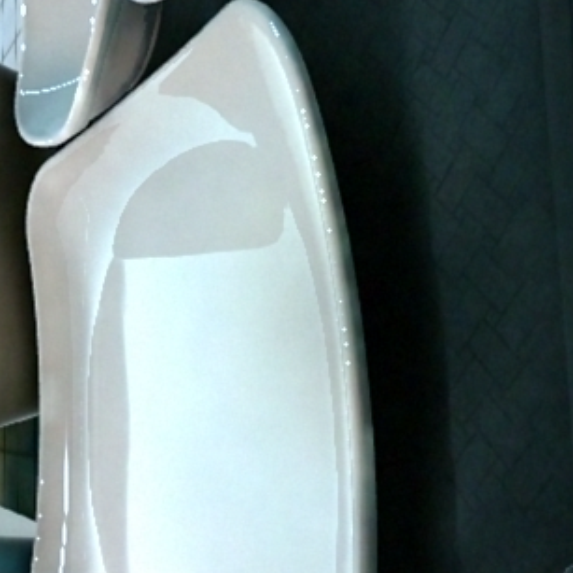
Q: How far away from the viewer does point x=303, y=224 sit in m? Answer in JSON.
A: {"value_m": 0.18}
Q: So is point x=480, y=443 further from the camera than 0.058 m, would you say? Answer in JSON.
A: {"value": true}
Q: Please tell me whether point x=288, y=140 or point x=519, y=17 is farther from the camera. Answer in JSON.
A: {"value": "point x=288, y=140"}
Q: point x=301, y=456 vs point x=139, y=454, which is further away
Answer in JSON.
A: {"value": "point x=139, y=454"}
